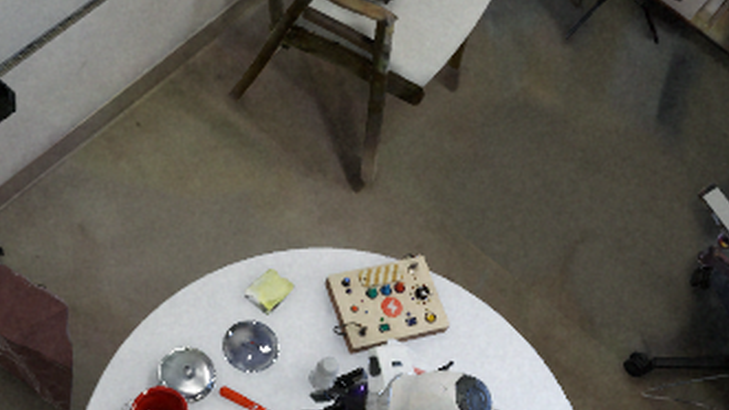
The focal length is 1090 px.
Query: Where along the depth axis is the round metal cookware @ x=194, y=378, counting from the camera? (in m)
Result: 1.81 metres
Query: How far off is the wooden busy board @ x=375, y=305 from whoever took this picture? (in m)
Result: 1.97 metres
Query: Of pixel x=20, y=289 and pixel x=210, y=203, which has the smaller depth?
Result: pixel x=20, y=289
Query: Is the camera more than 2 metres away from pixel x=439, y=131?
Result: yes
